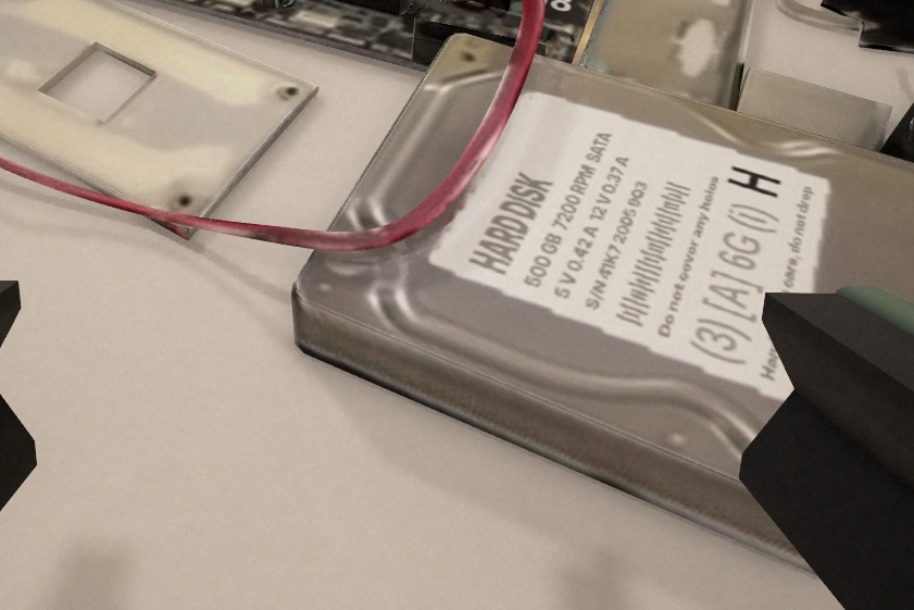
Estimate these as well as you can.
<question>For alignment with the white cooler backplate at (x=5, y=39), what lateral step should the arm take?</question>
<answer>For the white cooler backplate: 111 mm left.</answer>
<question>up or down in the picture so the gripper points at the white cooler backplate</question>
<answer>Shift up.</answer>
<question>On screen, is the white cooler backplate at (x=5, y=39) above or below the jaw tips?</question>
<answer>In the image, the white cooler backplate at (x=5, y=39) is above the jaw tips.</answer>
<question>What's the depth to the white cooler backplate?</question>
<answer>About 247 mm.</answer>
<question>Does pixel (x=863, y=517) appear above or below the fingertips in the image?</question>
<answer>In the image, pixel (x=863, y=517) is below the fingertips.</answer>
